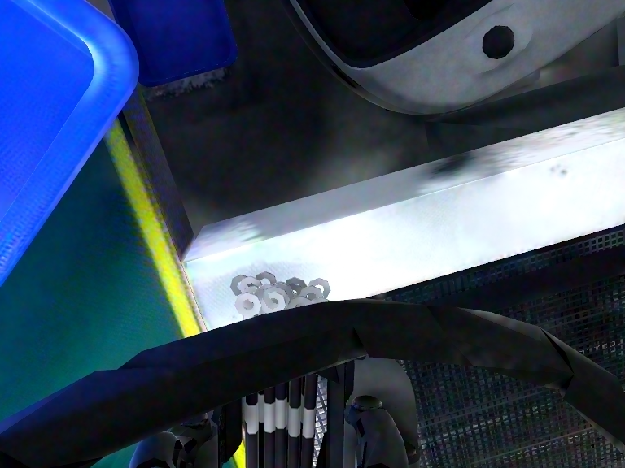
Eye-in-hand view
How far is pixel (x=502, y=75) from where the picture was taken? Answer in a sentence.
Answer: It's about 72.1 centimetres away.
Report the point-to-point distance between pixel (x=263, y=416) and pixel (x=502, y=75). Tell me briefly.
Answer: Somewhere around 72.7 centimetres.
Which one is less deep in the scene, pixel (x=365, y=408) or pixel (x=233, y=283)? Tell me briefly.
Answer: Looks like pixel (x=365, y=408).
Taking 7.6 centimetres as the threshold, is pixel (x=263, y=416) beyond it from the camera?
Answer: yes
How far does pixel (x=15, y=19) lie from the point of view of this shot? Answer in a sentence.
Answer: It's roughly 20.7 centimetres from the lens.
How far is pixel (x=528, y=71) from where the picture was taken? Answer in a sentence.
Answer: That's 73.4 centimetres.
